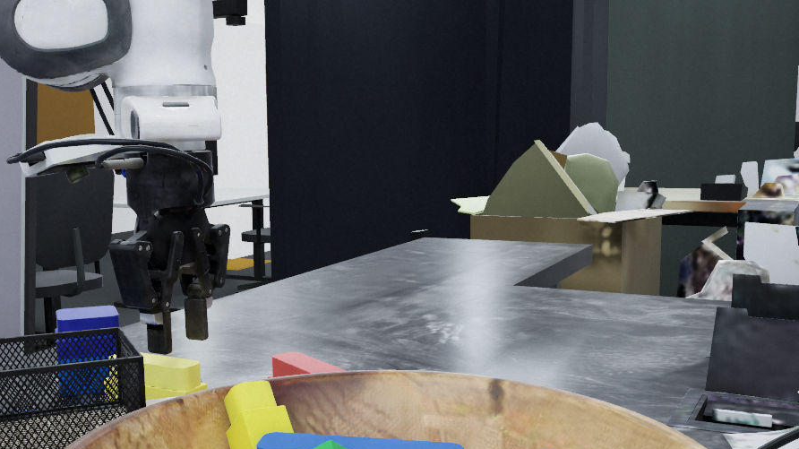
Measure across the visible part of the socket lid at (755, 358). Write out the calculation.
Actual size ≈ 8.1 cm
Endpoints: (751, 396), (761, 317)
Apparent size = √((761 − 751)² + (396 − 317)²) = 80 px
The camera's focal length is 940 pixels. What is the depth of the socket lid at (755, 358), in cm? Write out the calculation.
Distance = focal length × actual size ÷ apparent size = 940 × 8.1 ÷ 80 = 95.2 cm
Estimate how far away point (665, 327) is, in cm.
118.5
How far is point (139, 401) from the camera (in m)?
0.628
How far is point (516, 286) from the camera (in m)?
1.487
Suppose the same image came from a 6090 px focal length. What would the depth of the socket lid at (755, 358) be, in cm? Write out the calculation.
Distance = focal length × actual size ÷ apparent size = 6090 × 8.1 ÷ 80 = 616.6 cm
